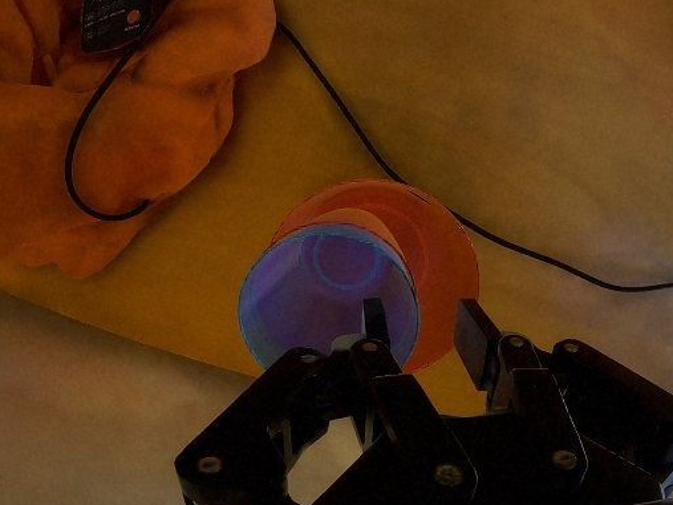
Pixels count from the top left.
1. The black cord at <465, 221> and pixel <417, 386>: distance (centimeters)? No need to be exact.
15 cm.
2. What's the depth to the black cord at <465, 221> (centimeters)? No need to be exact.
23 cm.
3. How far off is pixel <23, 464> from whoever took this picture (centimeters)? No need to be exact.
19 cm.
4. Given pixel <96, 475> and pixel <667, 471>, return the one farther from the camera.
Pixel <96, 475>.
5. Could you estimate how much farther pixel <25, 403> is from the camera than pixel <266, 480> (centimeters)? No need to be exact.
17 cm.
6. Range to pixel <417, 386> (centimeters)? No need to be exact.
10 cm.
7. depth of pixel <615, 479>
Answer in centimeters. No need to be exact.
7 cm.
